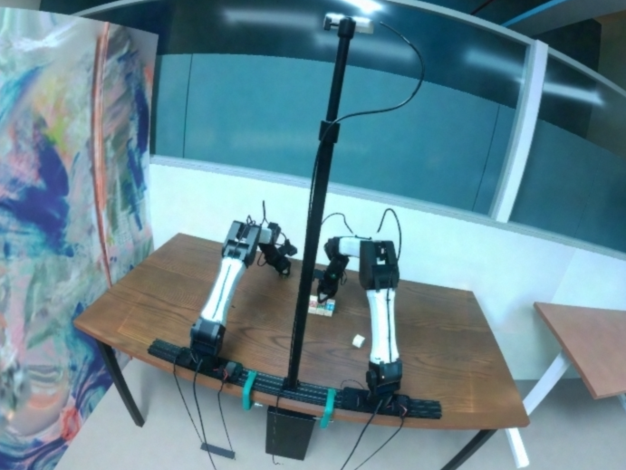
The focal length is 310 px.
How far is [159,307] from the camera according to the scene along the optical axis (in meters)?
1.015

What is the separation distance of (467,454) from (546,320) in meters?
0.821

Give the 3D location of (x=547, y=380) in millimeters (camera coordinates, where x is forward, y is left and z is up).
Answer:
(1152, -1233, -789)

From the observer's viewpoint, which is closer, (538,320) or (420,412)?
(420,412)

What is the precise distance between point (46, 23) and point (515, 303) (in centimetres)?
254.1

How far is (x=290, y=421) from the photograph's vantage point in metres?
1.039

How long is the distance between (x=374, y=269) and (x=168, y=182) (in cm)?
127.2

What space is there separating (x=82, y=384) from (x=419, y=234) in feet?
6.077

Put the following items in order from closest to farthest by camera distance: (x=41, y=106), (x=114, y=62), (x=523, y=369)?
1. (x=41, y=106)
2. (x=114, y=62)
3. (x=523, y=369)

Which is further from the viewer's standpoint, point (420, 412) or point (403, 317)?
point (403, 317)

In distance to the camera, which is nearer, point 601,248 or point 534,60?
point 534,60

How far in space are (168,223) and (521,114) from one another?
196.1cm

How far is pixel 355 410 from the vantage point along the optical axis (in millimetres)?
753

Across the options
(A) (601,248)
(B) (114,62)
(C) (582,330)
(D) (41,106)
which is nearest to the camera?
(D) (41,106)

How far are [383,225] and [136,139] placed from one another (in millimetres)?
1316

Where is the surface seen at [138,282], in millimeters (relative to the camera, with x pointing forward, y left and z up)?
(1111, 722, -201)

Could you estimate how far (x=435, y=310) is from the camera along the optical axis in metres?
1.246

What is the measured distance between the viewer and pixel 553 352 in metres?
1.591

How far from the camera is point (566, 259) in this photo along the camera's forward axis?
1324 mm

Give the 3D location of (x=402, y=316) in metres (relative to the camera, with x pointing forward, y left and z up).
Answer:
(1.186, -0.366, -0.336)

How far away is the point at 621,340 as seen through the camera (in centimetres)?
103.8

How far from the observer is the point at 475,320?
3.930 feet

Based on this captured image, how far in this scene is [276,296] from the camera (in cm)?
120.5
